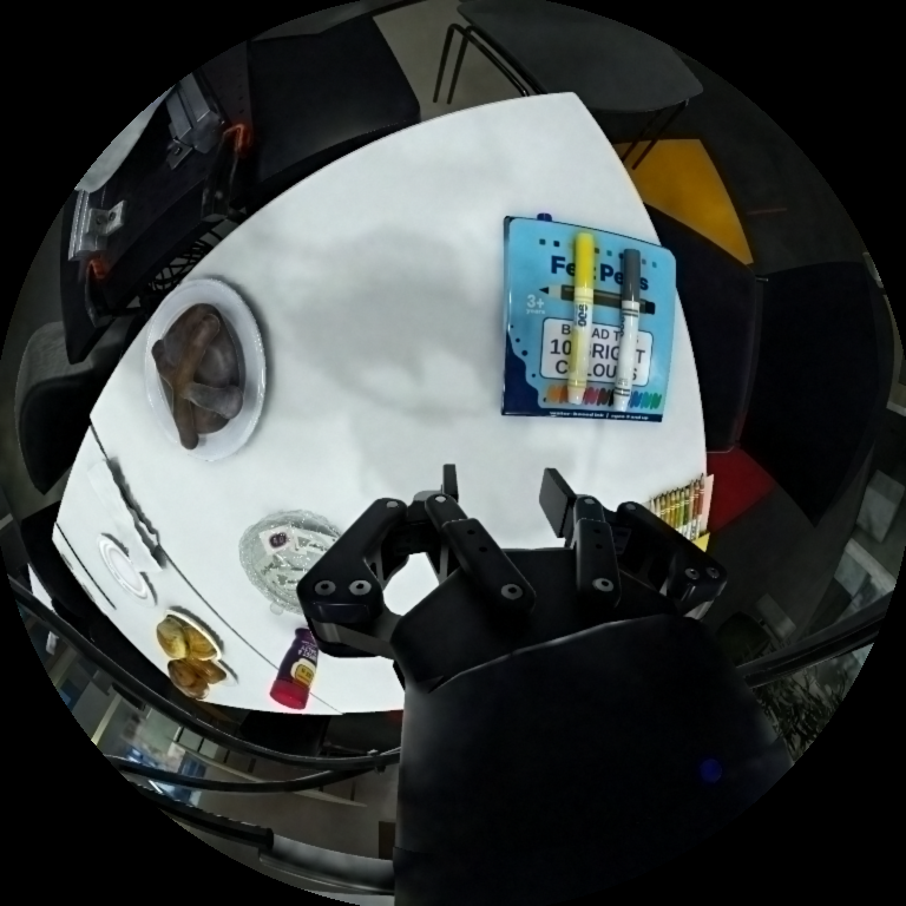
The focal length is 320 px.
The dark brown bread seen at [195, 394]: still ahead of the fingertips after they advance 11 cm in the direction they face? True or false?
false
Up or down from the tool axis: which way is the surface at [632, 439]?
down
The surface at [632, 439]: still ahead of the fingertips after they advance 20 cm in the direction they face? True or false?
false
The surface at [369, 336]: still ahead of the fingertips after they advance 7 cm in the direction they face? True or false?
true
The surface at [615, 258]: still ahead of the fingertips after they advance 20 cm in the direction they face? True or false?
false
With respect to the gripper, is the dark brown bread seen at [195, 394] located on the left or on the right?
left
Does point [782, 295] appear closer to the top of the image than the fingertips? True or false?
true
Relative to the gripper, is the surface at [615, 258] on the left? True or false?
false
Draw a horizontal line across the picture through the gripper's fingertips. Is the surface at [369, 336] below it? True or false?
false
